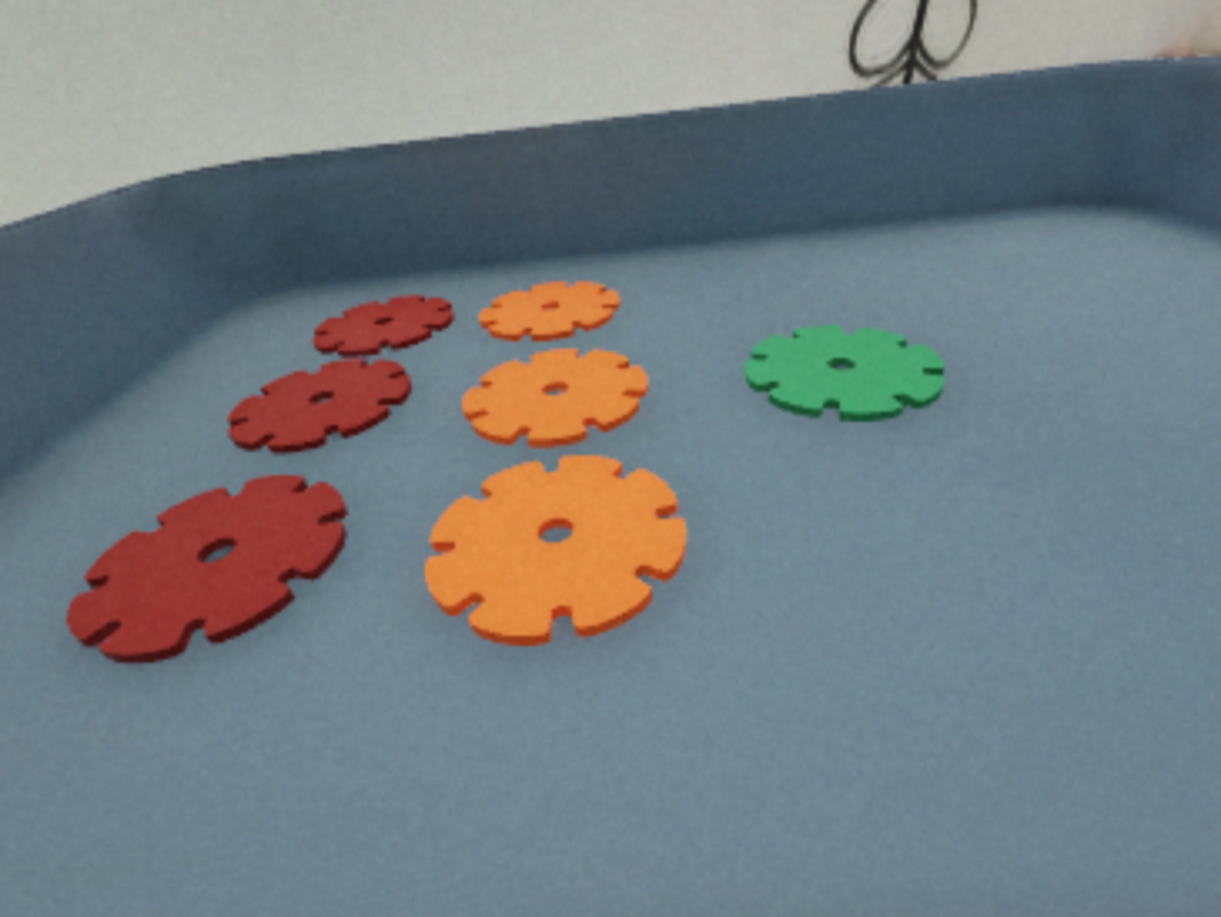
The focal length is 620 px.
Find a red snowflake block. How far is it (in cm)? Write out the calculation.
Pixel: (362, 322)
Edges: (311, 340), (454, 311)
Apparent size = sqrt((454 - 311)**2 + (340 - 311)**2) = 146 px
Physical size ~ 3.3 cm
Distance = focal length * physical size / apparent size = 620 * 3.3 / 146 = 14.0 cm
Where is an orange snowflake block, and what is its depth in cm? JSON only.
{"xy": [520, 610], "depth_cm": 7.0}
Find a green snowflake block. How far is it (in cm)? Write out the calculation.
Pixel: (918, 383)
Edges: (746, 365), (943, 381)
Apparent size = sqrt((943 - 746)**2 + (381 - 365)**2) = 198 px
Physical size ~ 3.2 cm
Distance = focal length * physical size / apparent size = 620 * 3.2 / 198 = 10.0 cm
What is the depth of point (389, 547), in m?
0.084
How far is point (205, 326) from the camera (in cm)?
16.0
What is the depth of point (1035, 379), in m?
0.103
